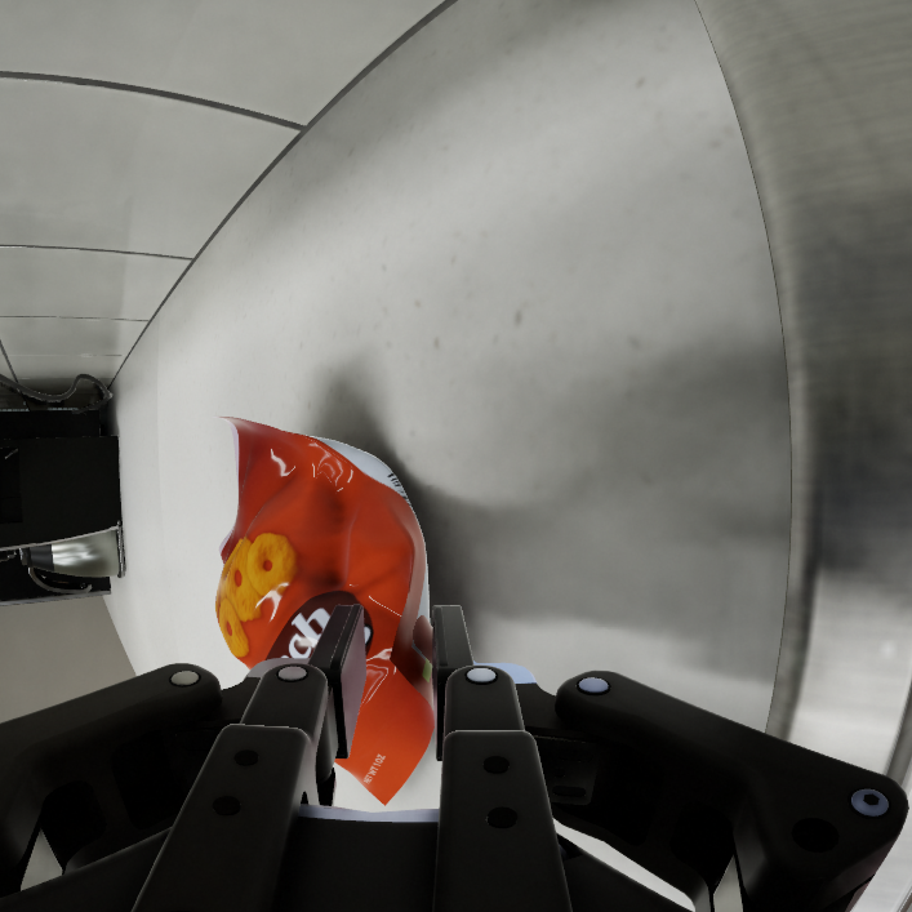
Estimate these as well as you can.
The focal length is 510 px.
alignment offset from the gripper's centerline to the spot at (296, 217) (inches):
2.3 left, 6.4 up
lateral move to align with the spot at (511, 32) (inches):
1.4 right
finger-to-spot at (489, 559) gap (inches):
1.5
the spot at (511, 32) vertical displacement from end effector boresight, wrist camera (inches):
7.4 up
